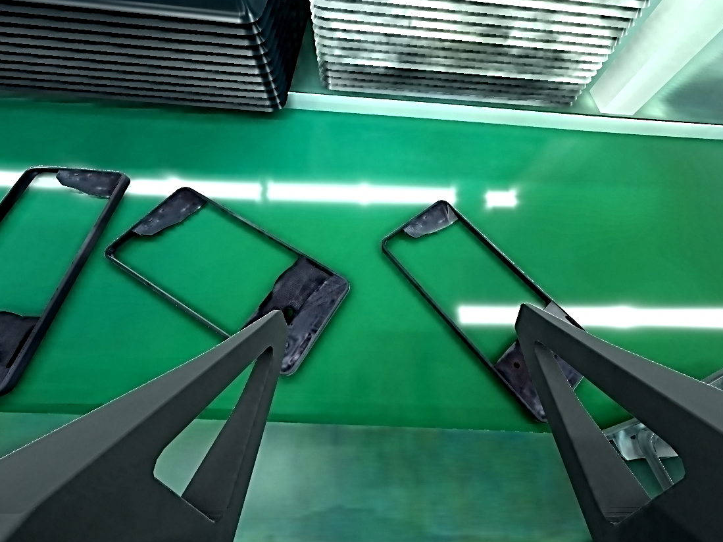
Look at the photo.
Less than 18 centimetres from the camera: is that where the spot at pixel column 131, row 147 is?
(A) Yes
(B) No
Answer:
B
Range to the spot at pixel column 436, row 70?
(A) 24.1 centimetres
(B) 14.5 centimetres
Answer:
A
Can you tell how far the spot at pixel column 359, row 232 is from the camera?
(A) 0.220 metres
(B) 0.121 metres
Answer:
A
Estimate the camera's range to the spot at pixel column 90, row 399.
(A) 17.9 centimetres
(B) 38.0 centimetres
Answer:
A
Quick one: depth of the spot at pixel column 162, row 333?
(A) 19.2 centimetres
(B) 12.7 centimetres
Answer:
A
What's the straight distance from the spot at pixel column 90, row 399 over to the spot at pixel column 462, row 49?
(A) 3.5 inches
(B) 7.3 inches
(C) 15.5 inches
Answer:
C
